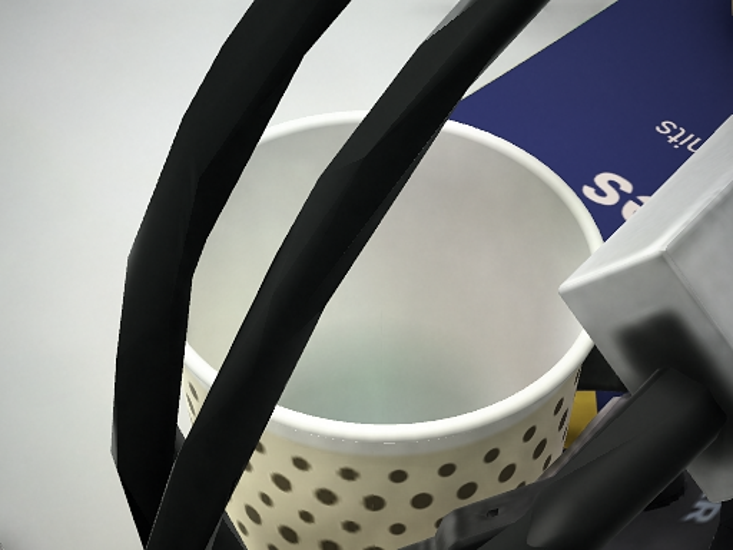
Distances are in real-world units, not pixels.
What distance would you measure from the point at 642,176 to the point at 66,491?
155 mm

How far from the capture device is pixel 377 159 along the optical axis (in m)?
0.18

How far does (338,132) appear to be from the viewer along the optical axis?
0.49m

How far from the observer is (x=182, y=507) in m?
0.20

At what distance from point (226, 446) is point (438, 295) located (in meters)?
0.32

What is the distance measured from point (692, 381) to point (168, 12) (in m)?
0.43

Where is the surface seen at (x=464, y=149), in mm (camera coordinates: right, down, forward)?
(19, -25, 490)

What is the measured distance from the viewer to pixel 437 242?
505 mm

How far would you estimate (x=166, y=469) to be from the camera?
205 millimetres

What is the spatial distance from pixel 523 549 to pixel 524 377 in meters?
0.22

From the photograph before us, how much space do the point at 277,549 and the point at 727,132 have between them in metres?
0.16

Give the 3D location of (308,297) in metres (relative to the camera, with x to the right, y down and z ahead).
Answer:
(-0.004, 0.002, 0.185)

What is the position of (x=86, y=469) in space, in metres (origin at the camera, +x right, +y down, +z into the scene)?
(-0.065, 0.045, 0.581)

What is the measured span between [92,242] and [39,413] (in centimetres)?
6.3

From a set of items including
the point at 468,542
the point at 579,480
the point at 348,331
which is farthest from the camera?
the point at 348,331

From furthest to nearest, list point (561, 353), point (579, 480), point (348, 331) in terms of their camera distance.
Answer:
1. point (348, 331)
2. point (561, 353)
3. point (579, 480)

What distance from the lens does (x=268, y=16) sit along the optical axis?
18.1 cm

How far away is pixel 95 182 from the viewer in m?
0.66

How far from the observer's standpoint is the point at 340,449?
1.424ft

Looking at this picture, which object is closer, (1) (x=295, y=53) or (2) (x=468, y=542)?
(1) (x=295, y=53)

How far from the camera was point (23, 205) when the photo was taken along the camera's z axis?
65.4 centimetres

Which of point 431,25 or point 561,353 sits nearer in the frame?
point 561,353

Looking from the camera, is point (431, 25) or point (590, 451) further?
point (431, 25)
